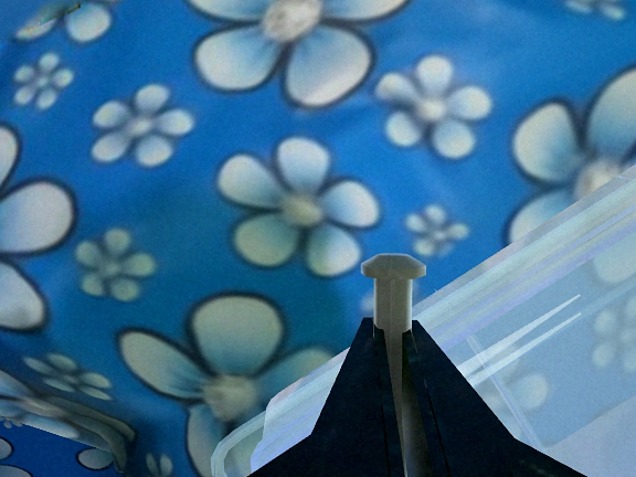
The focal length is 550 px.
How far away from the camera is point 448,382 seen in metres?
0.056

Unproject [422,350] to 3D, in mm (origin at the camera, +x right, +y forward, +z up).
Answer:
(12, 63, -13)

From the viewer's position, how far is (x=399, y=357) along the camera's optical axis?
68 mm

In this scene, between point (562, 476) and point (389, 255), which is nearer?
point (562, 476)

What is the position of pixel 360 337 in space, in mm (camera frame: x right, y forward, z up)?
(5, 66, -12)

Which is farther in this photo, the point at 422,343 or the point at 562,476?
the point at 422,343

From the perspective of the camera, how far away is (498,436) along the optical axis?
0.152 feet

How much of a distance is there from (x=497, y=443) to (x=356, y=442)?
0.039 ft

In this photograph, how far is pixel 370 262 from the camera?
0.223ft

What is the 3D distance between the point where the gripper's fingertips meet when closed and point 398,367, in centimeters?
1.0

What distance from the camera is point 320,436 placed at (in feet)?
0.153

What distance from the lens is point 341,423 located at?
4.9 centimetres

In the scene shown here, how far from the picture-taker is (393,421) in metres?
0.049

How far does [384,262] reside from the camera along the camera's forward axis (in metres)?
0.066

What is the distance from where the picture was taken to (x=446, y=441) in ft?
0.151

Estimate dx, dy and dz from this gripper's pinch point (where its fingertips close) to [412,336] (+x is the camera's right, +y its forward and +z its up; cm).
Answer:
(0.2, -1.0, 0.0)

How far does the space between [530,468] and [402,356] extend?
0.026 m

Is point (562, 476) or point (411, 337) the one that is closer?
point (562, 476)

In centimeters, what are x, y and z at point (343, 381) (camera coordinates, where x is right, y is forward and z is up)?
(0.3, 5.6, -1.5)
